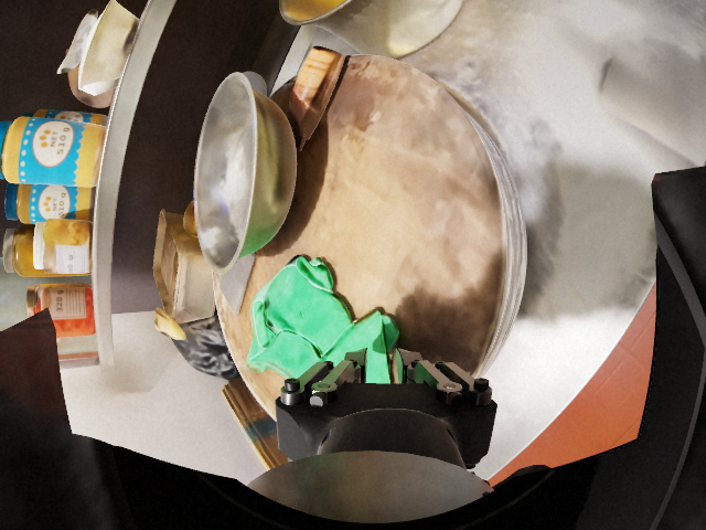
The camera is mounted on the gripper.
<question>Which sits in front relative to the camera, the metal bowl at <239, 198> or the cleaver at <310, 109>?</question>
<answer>The cleaver</answer>
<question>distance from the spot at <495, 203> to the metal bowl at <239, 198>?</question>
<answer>27.3 cm</answer>
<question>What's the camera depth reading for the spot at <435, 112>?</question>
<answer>20.4 cm</answer>
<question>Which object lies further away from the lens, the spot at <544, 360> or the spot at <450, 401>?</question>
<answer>The spot at <544, 360></answer>
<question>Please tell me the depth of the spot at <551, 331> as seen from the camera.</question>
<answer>22.6 cm</answer>
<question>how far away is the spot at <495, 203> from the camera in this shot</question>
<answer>17.9 cm</answer>
